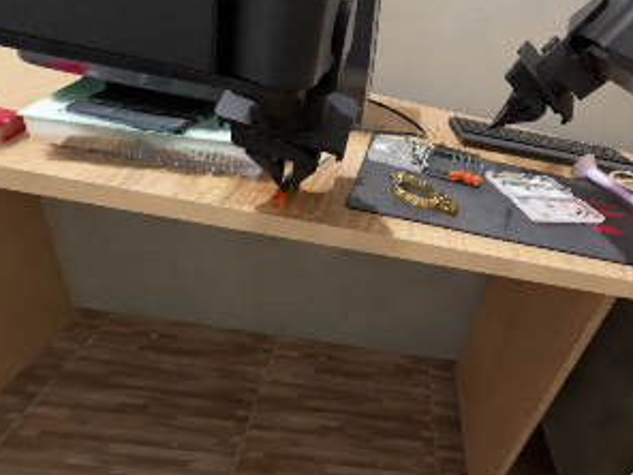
- Estimate how far from the lens the gold wristwatch at 400,178 is. A rough figure will do.
- The camera's distance to the gold wristwatch at 400,178 comes out to 0.46 m.
- What's the camera-distance offset of point 114,227 beyond the black keyboard at 486,138? A rough figure will do.
- The camera's distance to point 114,227 is greater than its distance to the black keyboard at 486,138 by 0.57 m.
- How much farther away does point 112,366 sit than point 351,174? A rough figure will do.
- Measured from the camera, point 112,366 sits behind point 351,174 by 0.73 m.
- How much farther from the camera is point 48,317 than point 315,20? A rough figure will do.
- Relative to point 315,20, point 48,317 is further back by 1.05 m.
- So is the lavender makeup brush at 580,170 further from the camera than 1 m, would you say? Reply YES or NO.
- NO
